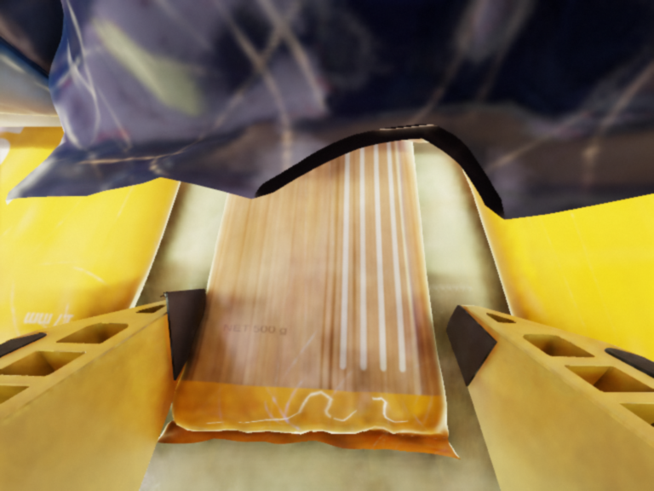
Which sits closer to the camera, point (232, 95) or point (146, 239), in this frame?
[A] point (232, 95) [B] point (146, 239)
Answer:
A
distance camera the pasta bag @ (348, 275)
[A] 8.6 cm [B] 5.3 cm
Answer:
A
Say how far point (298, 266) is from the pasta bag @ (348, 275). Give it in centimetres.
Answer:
1.7 cm
